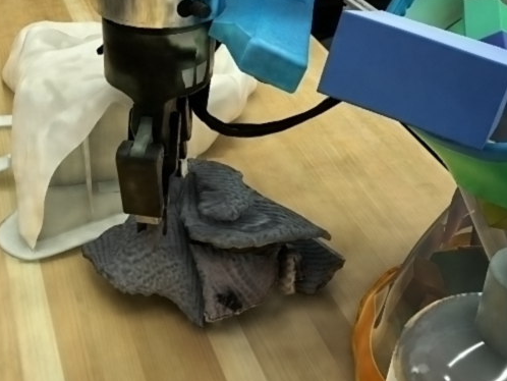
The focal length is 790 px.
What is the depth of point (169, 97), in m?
0.513
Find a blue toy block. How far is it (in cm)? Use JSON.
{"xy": [454, 82], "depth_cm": 31.7}
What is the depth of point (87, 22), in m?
0.877
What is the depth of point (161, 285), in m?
0.573
